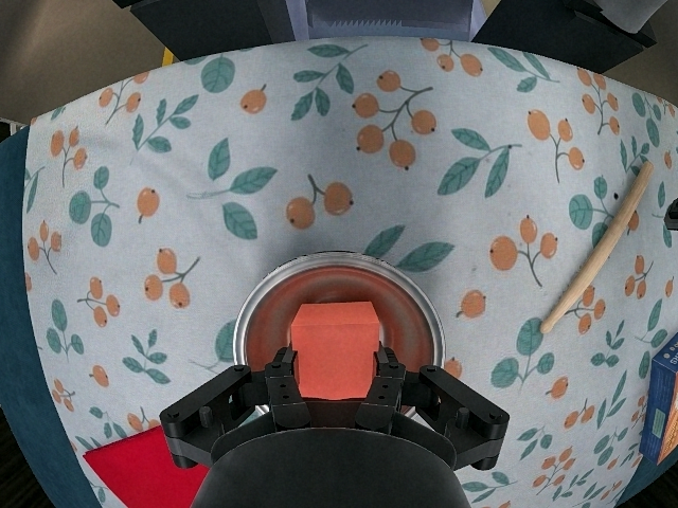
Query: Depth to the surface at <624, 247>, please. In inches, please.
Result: about 8.8 inches
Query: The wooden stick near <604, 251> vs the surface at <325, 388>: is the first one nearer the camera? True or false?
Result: false
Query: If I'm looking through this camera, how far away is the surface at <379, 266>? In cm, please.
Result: about 17.2 centimeters
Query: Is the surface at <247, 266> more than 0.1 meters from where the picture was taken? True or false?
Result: true
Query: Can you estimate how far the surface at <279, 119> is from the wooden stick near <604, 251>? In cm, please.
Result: about 30.6 centimeters
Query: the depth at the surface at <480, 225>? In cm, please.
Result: about 22.3 centimeters
